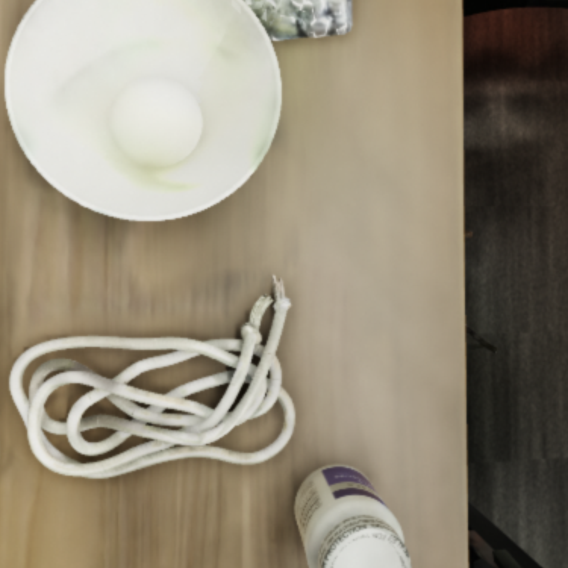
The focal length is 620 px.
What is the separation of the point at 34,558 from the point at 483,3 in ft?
2.507

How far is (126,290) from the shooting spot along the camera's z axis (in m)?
0.338

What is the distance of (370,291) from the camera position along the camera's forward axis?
0.349 metres

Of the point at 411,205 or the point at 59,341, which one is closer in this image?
the point at 59,341

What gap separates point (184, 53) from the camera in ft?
1.060

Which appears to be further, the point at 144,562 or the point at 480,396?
the point at 480,396

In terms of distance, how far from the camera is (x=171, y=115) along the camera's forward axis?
335mm

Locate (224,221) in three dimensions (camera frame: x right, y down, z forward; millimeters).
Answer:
(-32, -34, 342)

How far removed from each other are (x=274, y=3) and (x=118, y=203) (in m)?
0.142

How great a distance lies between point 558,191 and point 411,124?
4.155 feet

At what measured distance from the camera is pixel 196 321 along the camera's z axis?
0.341 meters

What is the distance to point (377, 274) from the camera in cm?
35.0

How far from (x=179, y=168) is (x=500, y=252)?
4.126 ft

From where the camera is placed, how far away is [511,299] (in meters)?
1.453

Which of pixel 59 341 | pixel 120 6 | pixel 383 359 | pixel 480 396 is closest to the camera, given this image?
pixel 120 6

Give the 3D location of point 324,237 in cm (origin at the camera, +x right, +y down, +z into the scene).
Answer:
(2.3, -2.7, 34.7)

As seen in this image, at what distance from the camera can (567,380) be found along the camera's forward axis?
4.809 ft
